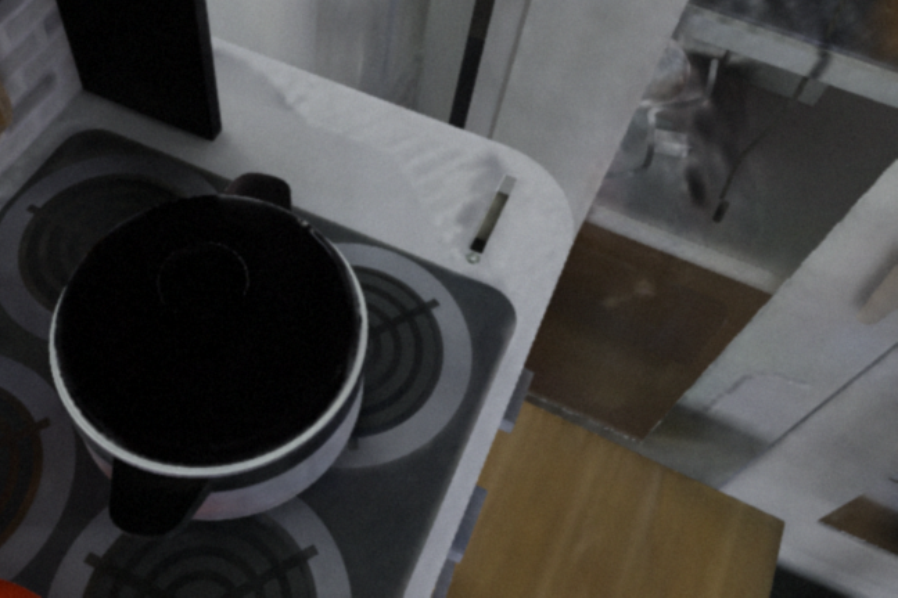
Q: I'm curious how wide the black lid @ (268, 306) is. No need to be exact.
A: Around 0.12m, I'd say.
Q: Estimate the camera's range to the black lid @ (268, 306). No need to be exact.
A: About 0.31m.
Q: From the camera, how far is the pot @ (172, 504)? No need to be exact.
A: I'd say 0.29m.
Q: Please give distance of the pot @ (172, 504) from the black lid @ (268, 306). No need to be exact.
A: About 0.08m.
